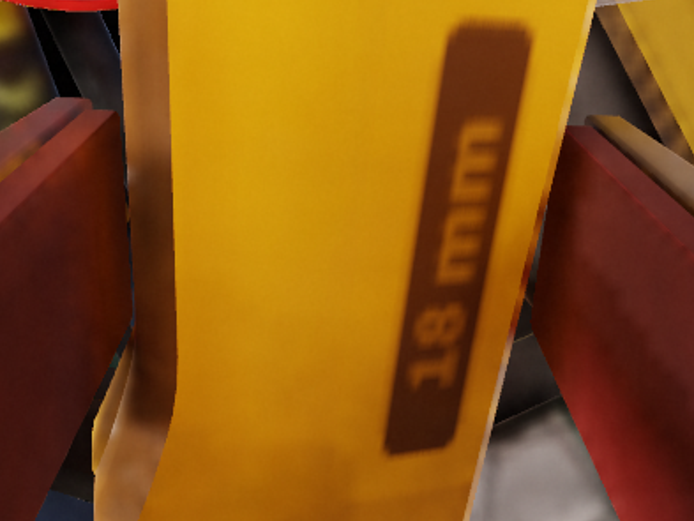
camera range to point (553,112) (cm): 5.9
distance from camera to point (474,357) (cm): 7.0
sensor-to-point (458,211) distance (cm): 6.2
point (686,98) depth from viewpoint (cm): 12.2
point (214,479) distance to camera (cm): 6.8
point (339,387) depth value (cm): 6.7
